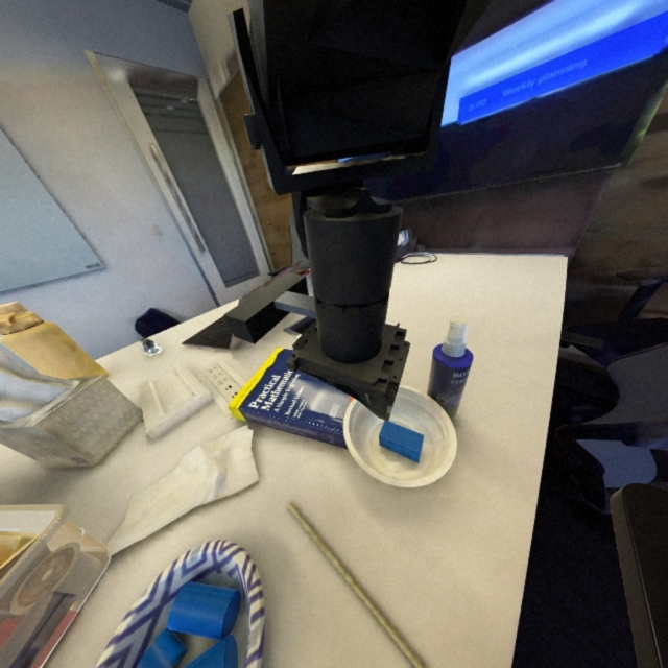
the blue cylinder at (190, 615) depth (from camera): 191 millimetres
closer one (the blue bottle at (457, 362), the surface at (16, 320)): the blue bottle at (457, 362)
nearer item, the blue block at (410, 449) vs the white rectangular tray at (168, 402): the blue block
